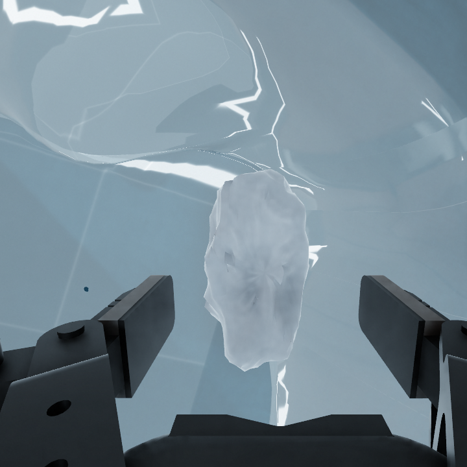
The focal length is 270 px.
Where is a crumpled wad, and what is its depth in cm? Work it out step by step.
Position in the image: (248, 287)
Endpoints: (255, 367), (258, 171)
Apparent size = √((258 − 255)² + (367 − 171)²) = 196 px
Physical size ≈ 8.9 cm
Distance = focal length × physical size / apparent size = 270 × 8.9 / 196 = 12.3 cm
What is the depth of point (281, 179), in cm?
13.0
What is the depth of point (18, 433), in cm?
3.0
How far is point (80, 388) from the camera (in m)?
0.037
